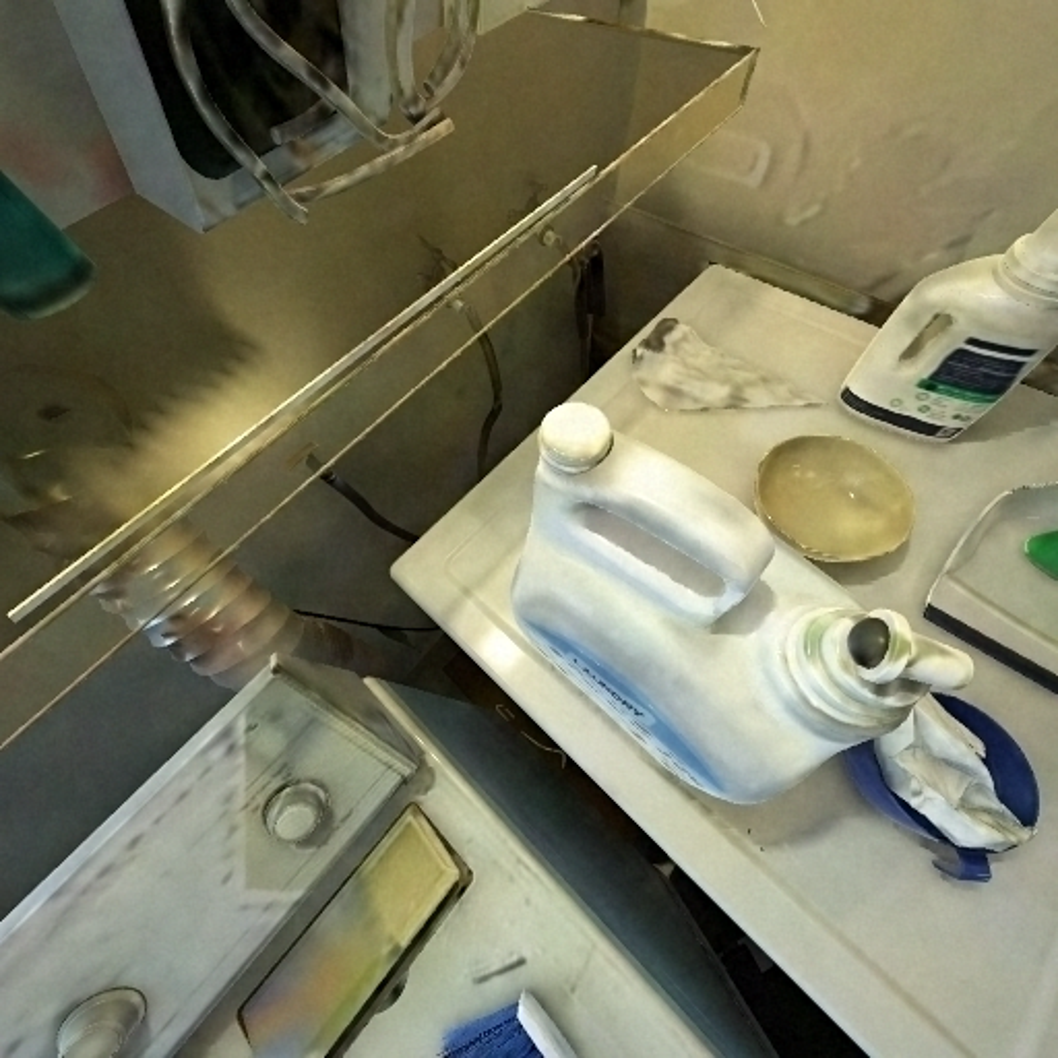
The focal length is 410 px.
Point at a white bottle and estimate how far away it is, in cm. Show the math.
Position in the image: (951, 383)
Edge pixels: (898, 308), (994, 404)
Span in the image = sqrt((994 - 898)^2 + (404 - 308)^2) = 136 px
Real span ≈ 14.1 cm
Distance from the camera = focal length * real span / span in the image = 410 * 14.1 / 136 = 42.5 cm
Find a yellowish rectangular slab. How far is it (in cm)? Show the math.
Position in the image: (306, 986)
Edge pixels: (318, 917), (386, 973)
Span in the image = sqrt((386 - 318)^2 + (973 - 917)^2) = 88 px
Real span ≈ 8.7 cm
Distance from the camera = focal length * real span / span in the image = 410 * 8.7 / 88 = 40.5 cm
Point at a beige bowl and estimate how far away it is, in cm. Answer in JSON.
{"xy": [864, 509], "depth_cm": 43.9}
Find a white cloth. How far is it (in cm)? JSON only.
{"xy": [676, 385], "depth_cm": 54.8}
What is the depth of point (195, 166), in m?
0.28
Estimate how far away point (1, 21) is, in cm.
26.1
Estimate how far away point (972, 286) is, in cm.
36.6
